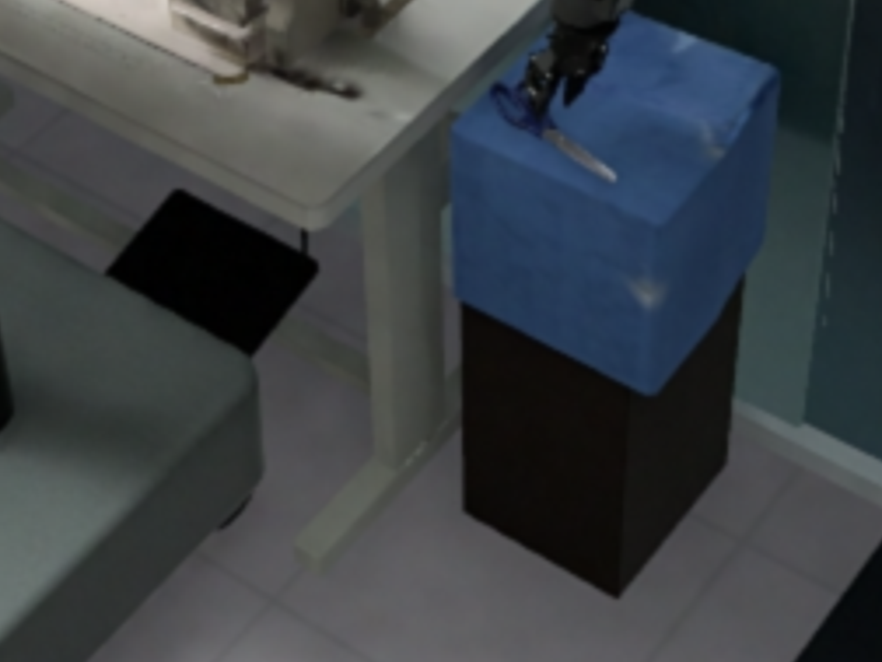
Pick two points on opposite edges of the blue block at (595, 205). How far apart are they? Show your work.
True span ~ 41.3 cm
Endpoints: (531, 335), (683, 31)
Apparent span = sqrt((683 - 531)**2 + (335 - 31)**2) = 340 px
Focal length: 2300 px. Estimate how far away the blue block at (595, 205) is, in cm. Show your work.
Distance = focal length * true span / apparent span = 2300 * 41.3 / 340 = 279.4 cm
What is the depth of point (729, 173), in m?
2.67
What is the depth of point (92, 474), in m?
2.94
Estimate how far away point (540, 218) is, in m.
2.69
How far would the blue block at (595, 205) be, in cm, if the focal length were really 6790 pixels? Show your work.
Distance = focal length * true span / apparent span = 6790 * 41.3 / 340 = 824.8 cm
